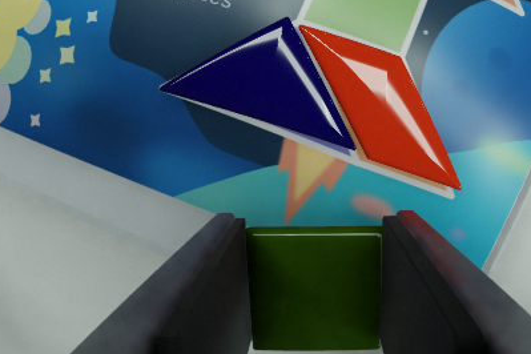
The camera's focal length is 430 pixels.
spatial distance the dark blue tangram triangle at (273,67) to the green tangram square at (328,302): 6.2 cm
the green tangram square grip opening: 2.9 cm
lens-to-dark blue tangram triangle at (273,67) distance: 11.1 cm
